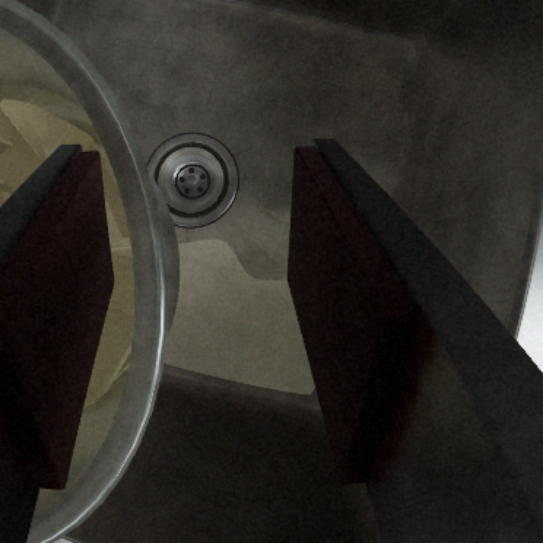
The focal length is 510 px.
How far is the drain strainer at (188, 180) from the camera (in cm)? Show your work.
Actual size ~ 8.3 cm
Endpoints: (157, 180), (224, 180)
Size in the image = 224 - 157 = 67 px
Depth = focal length * actual size / size in the image = 510 * 8.3 / 67 = 63.2 cm
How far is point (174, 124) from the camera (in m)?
0.627
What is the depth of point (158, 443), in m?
0.427
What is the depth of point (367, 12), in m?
0.573
